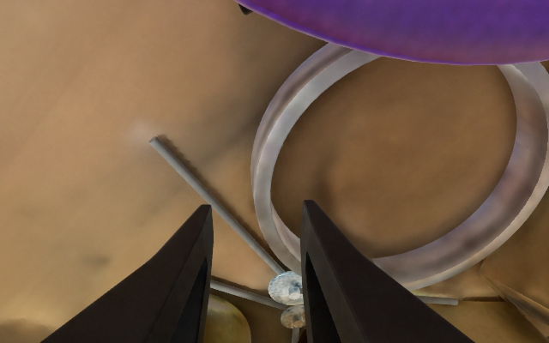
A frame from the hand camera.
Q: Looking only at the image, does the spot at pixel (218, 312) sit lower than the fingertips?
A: yes
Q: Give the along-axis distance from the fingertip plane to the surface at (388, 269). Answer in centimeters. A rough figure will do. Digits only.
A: 1
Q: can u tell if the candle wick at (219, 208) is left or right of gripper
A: left
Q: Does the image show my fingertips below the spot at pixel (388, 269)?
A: no
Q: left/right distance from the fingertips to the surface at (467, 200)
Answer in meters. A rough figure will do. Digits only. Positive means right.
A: +0.08
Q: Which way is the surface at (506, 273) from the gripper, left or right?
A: right
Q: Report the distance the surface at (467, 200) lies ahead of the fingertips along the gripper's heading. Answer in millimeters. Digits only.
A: 24
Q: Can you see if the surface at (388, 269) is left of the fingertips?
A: no
